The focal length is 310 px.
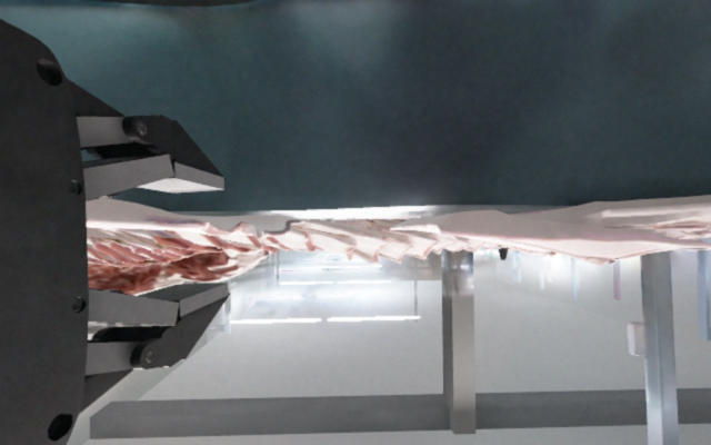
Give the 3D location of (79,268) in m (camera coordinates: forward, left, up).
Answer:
(0.064, 0.057, -0.010)

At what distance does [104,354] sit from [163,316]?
0.019 meters

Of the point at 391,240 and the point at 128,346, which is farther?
the point at 391,240

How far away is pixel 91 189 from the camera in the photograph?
3.22 inches

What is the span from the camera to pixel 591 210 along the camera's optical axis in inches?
9.17

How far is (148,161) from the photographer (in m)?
0.102

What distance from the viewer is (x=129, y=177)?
0.310 feet

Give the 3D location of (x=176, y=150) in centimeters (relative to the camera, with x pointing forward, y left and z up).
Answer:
(11.8, 6.8, 2.7)

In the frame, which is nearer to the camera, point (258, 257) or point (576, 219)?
point (576, 219)

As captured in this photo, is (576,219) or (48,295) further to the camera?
(576,219)

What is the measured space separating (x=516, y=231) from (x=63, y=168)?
239mm

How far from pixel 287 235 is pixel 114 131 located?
0.496 meters

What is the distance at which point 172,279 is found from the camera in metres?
1.251

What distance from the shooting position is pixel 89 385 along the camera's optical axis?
3.32 inches

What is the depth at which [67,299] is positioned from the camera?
0.202 feet

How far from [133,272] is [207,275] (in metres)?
0.281

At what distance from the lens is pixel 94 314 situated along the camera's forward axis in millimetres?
81
